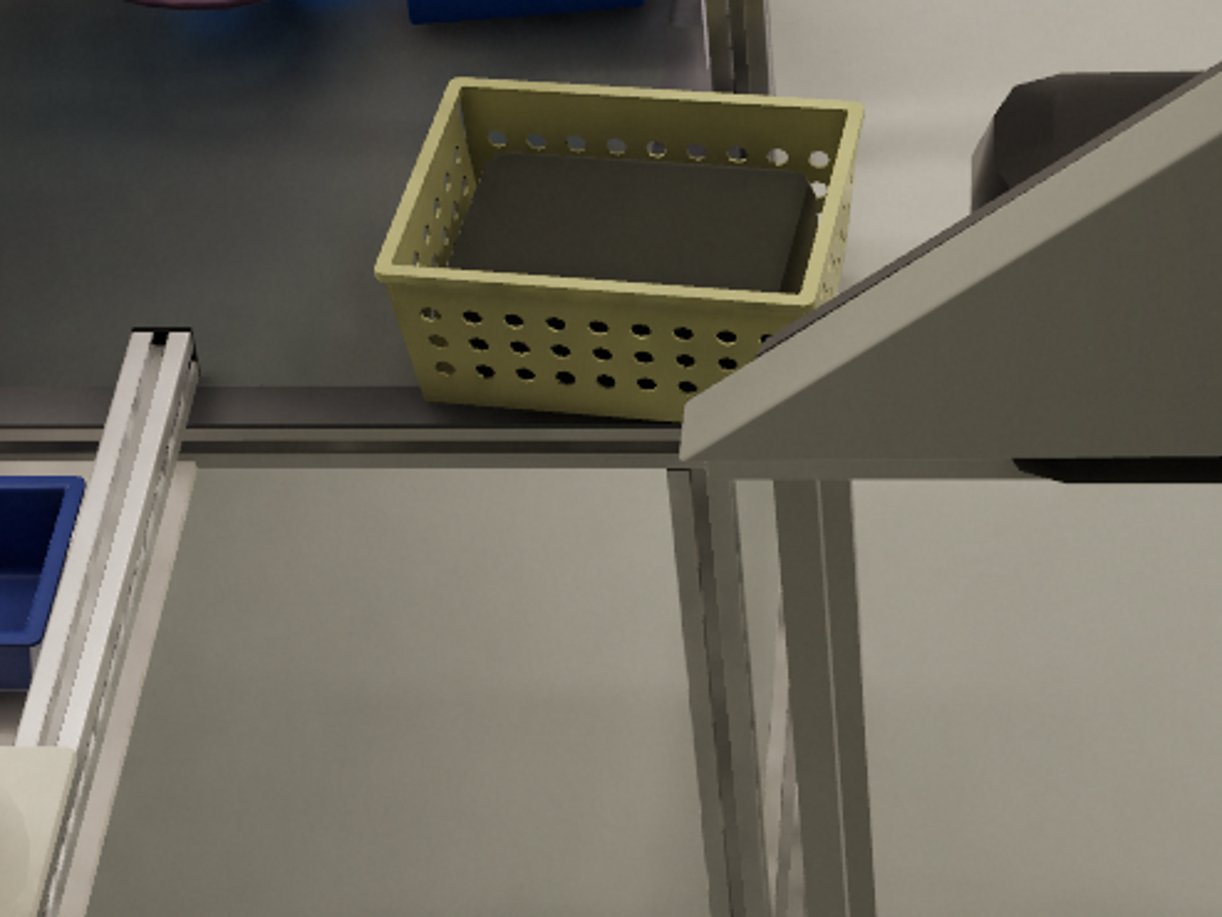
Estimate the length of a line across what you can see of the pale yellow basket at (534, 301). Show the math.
Actual size ≈ 21.5 cm
Opposite edges: (387, 238), (842, 266)
Apparent size = √((842 − 387)² + (266 − 238)²) = 456 px
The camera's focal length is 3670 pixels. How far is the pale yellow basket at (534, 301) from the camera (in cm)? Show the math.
Distance from the camera = focal length × actual size / apparent size = 3670 × 21.5 / 456 = 173.0 cm
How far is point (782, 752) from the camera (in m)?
2.366
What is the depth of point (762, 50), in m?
1.845
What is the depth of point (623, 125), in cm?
181.1
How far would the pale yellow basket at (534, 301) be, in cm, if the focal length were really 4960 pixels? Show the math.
Distance from the camera = focal length × actual size / apparent size = 4960 × 21.5 / 456 = 233.9 cm
